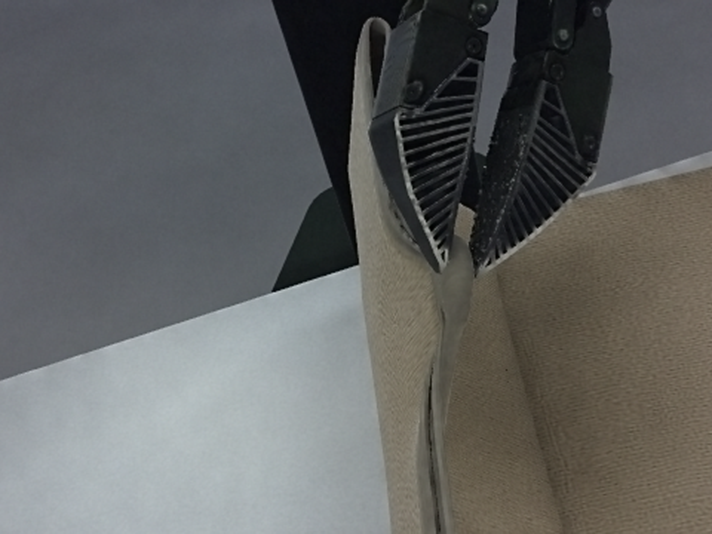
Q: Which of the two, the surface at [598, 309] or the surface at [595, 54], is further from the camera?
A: The surface at [598, 309].
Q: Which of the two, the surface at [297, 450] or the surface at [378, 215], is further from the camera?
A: The surface at [297, 450].
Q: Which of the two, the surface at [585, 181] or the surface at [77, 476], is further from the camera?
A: The surface at [77, 476].
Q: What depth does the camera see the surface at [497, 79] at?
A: 206 cm.
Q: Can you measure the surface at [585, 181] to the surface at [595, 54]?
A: 4 cm.
